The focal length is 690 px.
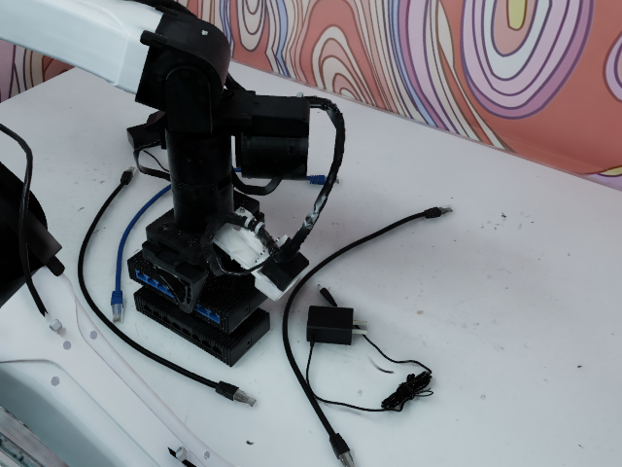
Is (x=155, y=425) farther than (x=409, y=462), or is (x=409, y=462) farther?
(x=409, y=462)

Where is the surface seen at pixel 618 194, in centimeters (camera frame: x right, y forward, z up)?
(43.3, 96.6, 5.5)

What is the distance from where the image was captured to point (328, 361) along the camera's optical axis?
0.724 m

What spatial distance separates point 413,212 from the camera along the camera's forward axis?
924 mm

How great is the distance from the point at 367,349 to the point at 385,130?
0.455m

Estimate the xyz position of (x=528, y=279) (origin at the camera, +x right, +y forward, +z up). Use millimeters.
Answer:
(262, 827, -56)

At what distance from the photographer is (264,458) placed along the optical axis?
24.96 inches

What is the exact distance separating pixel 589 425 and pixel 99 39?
0.566 meters

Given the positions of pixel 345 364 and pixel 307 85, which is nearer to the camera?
pixel 345 364

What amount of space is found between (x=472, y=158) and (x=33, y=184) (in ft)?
2.084

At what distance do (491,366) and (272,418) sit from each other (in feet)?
0.778

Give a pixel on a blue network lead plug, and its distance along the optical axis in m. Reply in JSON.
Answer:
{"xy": [117, 311], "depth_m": 0.759}

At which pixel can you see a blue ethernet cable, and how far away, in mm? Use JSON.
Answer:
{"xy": [166, 189], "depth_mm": 939}

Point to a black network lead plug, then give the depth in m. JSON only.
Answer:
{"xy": [247, 397], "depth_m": 0.675}

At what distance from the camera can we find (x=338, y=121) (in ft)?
1.942

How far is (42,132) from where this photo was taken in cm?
106.2

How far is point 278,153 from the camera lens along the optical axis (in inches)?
23.29

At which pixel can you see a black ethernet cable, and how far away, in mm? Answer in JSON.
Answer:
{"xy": [312, 273], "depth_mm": 820}

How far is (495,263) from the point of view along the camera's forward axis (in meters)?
0.849

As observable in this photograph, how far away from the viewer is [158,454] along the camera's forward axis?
377 mm

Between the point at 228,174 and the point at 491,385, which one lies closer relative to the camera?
the point at 228,174
